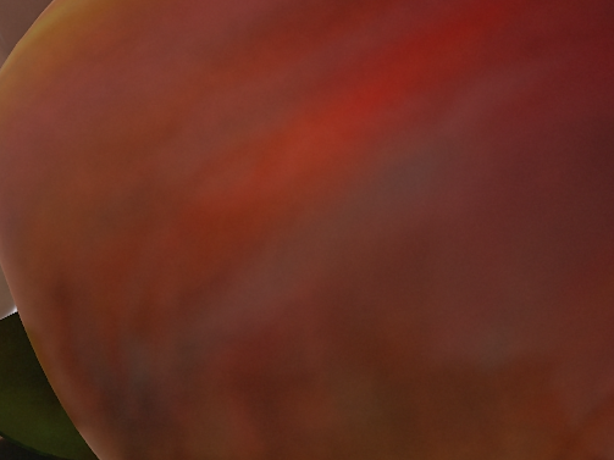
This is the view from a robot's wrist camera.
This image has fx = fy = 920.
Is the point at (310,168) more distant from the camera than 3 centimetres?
Yes.
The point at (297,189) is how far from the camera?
About 4.4 centimetres.
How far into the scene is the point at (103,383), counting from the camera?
About 4.9 centimetres.
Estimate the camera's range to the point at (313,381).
About 4.6 centimetres.
